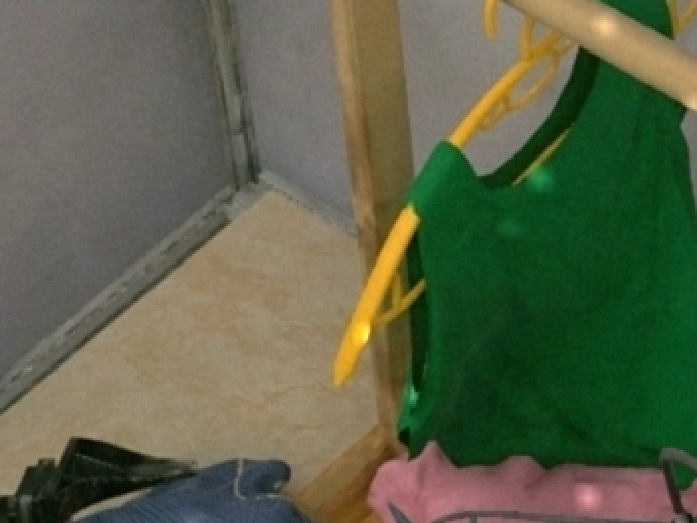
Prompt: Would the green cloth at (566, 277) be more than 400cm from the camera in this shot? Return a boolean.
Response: False

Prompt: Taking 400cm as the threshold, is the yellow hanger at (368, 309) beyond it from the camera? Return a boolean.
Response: False

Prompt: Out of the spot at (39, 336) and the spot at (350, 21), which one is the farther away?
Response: Of the pair the spot at (39, 336) and the spot at (350, 21), the one farther out is the spot at (39, 336).

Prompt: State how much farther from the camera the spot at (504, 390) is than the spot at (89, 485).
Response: The depth of the spot at (504, 390) exceeds that of the spot at (89, 485) by 34cm.

